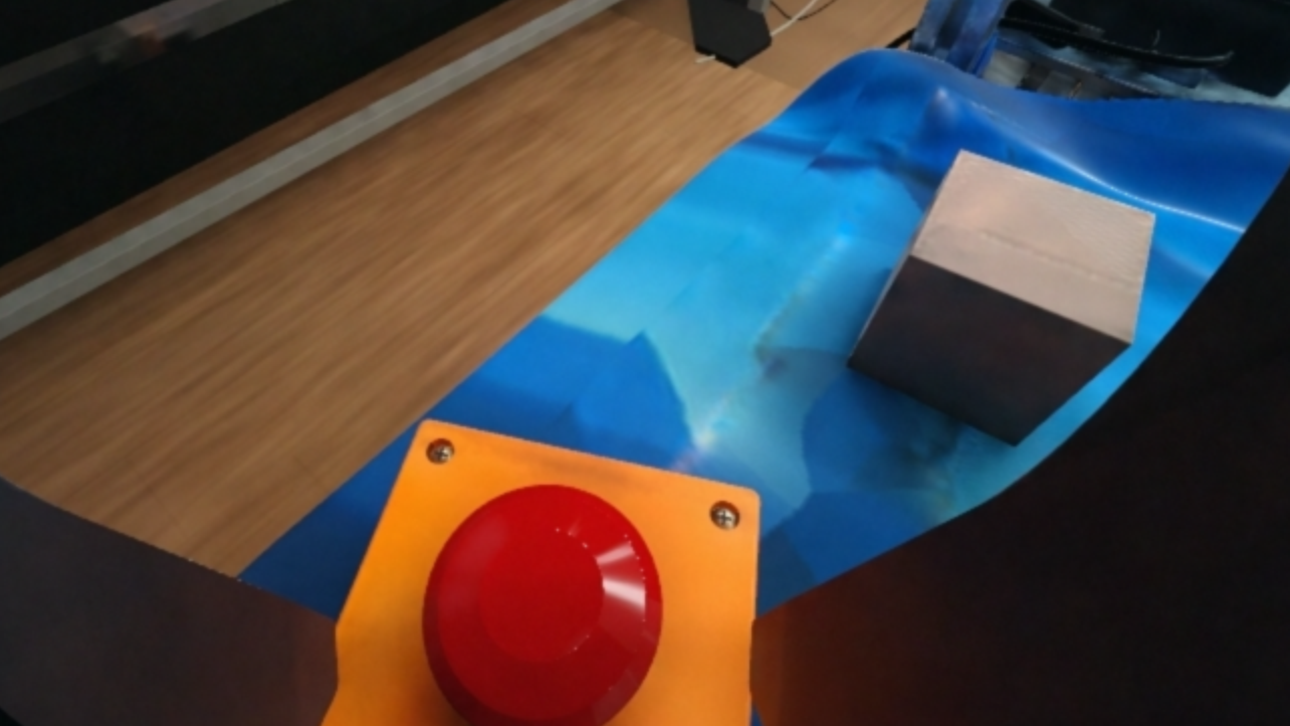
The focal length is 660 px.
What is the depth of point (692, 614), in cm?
12.7
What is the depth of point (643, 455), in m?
0.218
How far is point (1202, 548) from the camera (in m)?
0.031
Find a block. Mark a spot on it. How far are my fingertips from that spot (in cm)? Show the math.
Where the fingertips would meet: at (543, 650), depth: about 10.0 cm
Block: at (1023, 250), depth: about 19.4 cm
Ahead = object depth - fingertip depth = 19.4 - 10.0 = 9.4 cm
Right of the fingertips: about 13.7 cm
Down from the fingertips: about -6.8 cm
Straight-line distance = sqrt(ahead^2 + right^2 + down^2) = sqrt(9.4^2 + 13.7^2 + (-6.8)^2) = 18.0 cm
